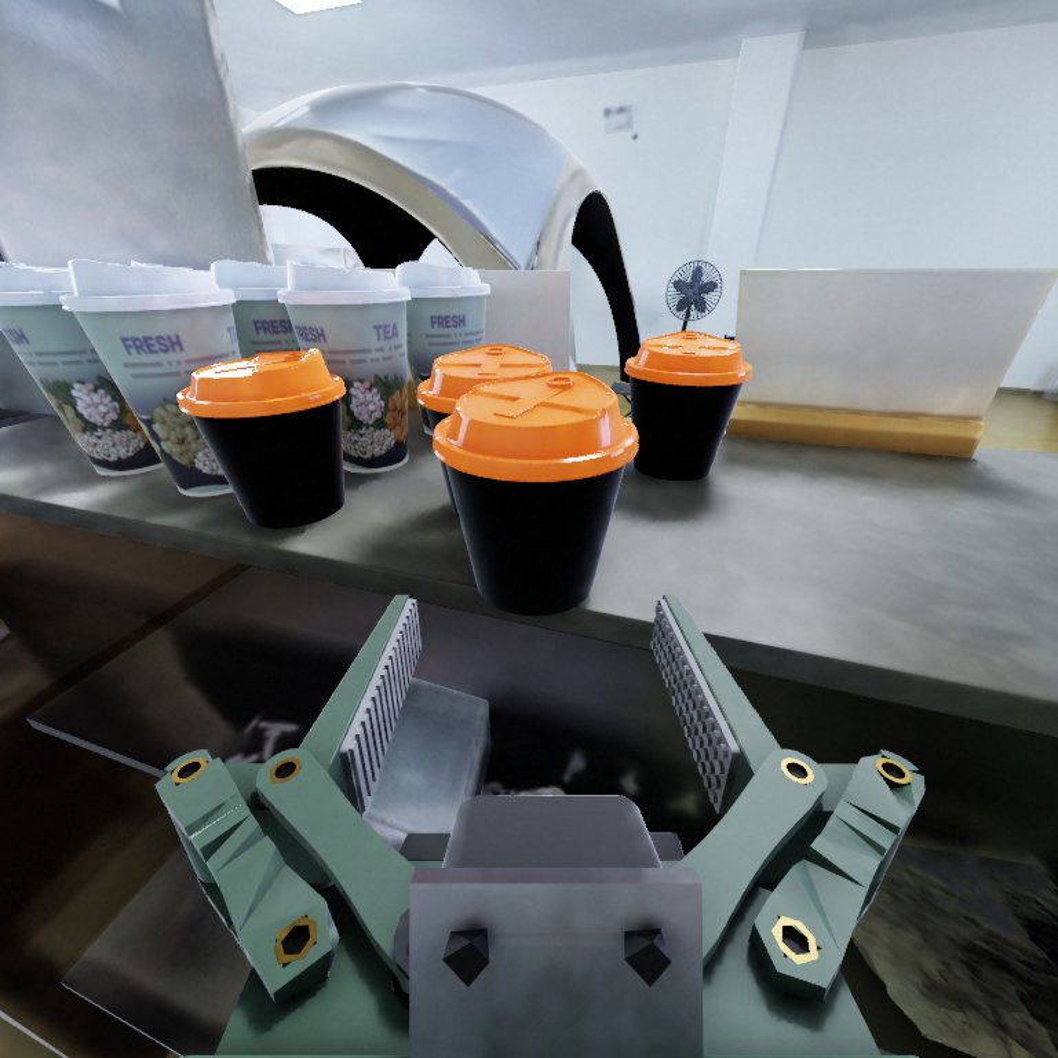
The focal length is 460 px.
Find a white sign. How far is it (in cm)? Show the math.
Position in the image: (916, 350)
Edge pixels: (882, 450), (898, 268)
Size in pixels = sqrt((898 - 882)^2 + (450 - 268)^2) = 183 px
Real size: about 15.1 cm
Distance = focal length * real size / size in pixels = 460 * 15.1 / 183 = 38.0 cm
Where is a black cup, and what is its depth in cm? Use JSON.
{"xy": [272, 453], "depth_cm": 27.3}
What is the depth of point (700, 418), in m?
0.34
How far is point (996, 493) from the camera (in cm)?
34.8
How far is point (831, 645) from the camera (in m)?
0.21
